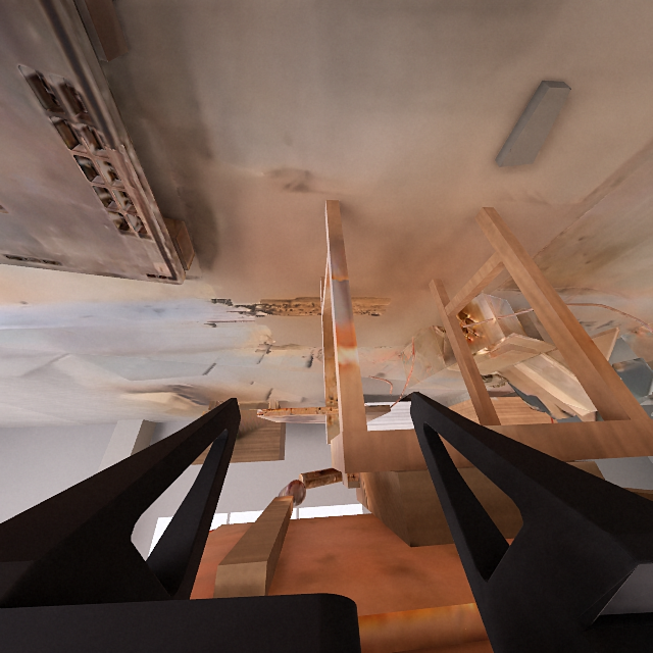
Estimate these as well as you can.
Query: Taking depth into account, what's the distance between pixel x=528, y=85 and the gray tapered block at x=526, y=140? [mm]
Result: 106 mm.
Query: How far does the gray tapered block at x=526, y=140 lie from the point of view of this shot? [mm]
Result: 542 mm.
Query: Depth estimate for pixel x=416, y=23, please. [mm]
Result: 409 mm.
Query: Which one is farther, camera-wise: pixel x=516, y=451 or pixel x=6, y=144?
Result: Pixel x=6, y=144.
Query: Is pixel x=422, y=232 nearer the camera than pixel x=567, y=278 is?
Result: Yep.
